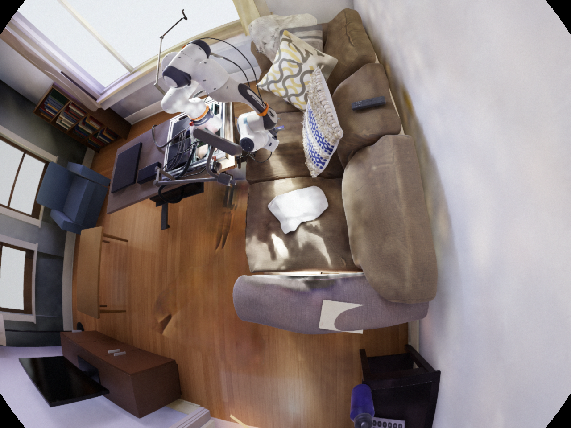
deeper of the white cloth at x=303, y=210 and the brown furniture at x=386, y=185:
The white cloth
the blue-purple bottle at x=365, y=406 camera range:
63.1 cm
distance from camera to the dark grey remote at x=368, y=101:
97.5 cm
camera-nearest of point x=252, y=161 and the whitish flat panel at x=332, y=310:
The whitish flat panel at x=332, y=310
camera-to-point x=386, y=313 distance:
83.5 cm
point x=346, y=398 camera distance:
130.6 cm
